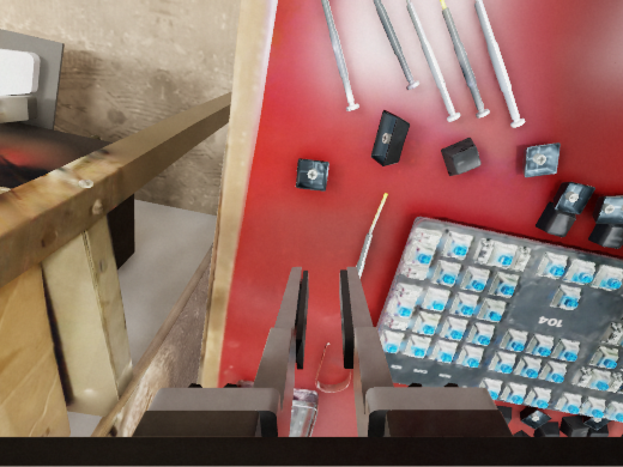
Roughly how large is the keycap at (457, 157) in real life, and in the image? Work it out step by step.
Real span: about 2.0 cm
Edges: (444, 163), (477, 150)
Span in pixels = sqrt((477 - 444)^2 + (163 - 150)^2) = 35 px
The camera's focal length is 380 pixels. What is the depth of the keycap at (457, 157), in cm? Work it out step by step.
Distance from the camera = focal length * real span / span in pixels = 380 * 2.0 / 35 = 21.7 cm
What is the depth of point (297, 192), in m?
0.23
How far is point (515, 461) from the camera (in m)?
0.06
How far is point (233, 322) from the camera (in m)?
0.28
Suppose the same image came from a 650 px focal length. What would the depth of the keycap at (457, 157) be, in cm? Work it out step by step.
Distance from the camera = focal length * real span / span in pixels = 650 * 2.0 / 35 = 37.1 cm
